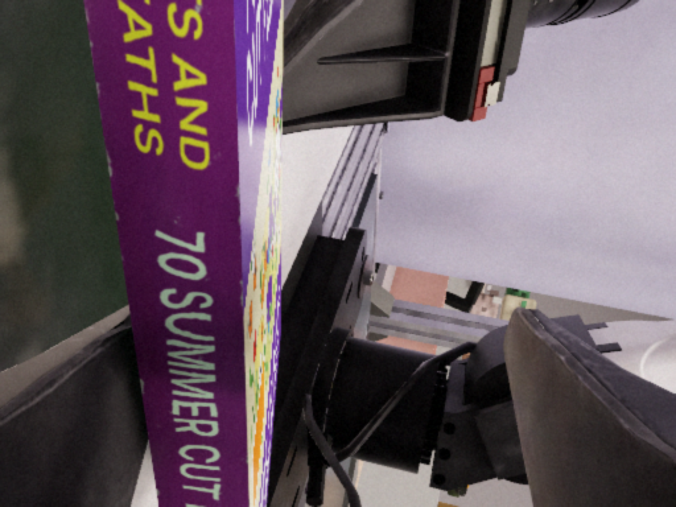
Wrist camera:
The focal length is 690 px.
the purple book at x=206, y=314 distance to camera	12 cm
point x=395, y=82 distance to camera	27 cm
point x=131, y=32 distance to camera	9 cm
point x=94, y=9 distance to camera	9 cm
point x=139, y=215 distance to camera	10 cm
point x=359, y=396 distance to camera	34 cm
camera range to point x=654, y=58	51 cm
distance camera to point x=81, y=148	15 cm
